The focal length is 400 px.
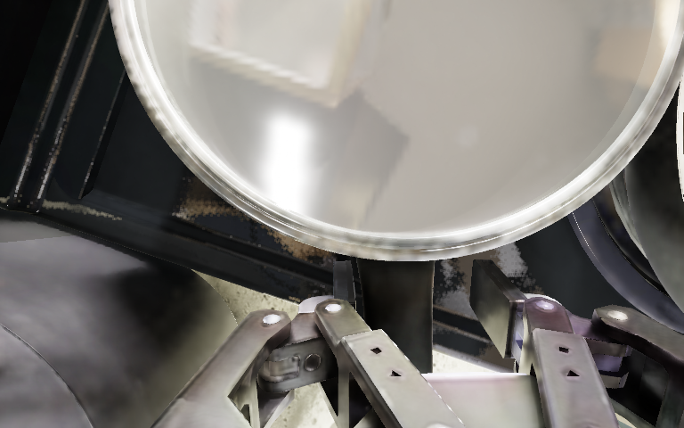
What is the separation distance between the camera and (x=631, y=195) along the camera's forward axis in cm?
19.6

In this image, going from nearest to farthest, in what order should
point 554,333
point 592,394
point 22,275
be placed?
point 592,394 → point 554,333 → point 22,275

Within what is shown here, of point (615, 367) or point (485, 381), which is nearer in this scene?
point (485, 381)

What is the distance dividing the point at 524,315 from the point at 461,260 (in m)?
0.109

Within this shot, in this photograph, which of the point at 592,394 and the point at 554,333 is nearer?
the point at 592,394

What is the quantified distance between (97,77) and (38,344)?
0.158 metres

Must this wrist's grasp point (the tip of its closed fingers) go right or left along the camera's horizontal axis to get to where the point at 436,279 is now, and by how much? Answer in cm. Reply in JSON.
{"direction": "right", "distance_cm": 2.6}

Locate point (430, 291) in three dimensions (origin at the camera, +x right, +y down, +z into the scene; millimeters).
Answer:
(31, 27, 139)

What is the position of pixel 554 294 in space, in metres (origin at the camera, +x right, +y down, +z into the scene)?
(0.123, 0.047, 0.229)

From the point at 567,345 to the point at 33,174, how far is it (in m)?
0.257

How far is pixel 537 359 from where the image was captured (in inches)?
3.63

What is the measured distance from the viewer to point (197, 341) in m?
0.199

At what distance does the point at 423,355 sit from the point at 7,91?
23.8cm

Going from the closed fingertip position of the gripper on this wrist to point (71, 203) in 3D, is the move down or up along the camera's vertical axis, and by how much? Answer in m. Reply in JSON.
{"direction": "up", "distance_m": 0.033}

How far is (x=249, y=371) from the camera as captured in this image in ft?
0.308

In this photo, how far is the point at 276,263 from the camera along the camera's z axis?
0.223 m

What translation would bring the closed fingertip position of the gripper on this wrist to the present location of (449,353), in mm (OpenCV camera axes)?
(31, 50, 49)

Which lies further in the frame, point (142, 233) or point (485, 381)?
point (142, 233)

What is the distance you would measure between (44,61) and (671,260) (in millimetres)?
320

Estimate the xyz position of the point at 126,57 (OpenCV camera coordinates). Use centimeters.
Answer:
(-7.1, -5.1, 13.0)

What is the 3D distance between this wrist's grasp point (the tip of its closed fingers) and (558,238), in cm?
11.5

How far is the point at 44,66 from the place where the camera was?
0.210 m

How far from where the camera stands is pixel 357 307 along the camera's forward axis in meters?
0.220

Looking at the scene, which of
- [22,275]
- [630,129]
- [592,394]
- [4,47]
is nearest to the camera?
[592,394]

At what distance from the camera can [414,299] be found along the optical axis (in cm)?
13.6

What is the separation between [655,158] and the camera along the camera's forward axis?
6.64 inches

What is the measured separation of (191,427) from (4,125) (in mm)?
217
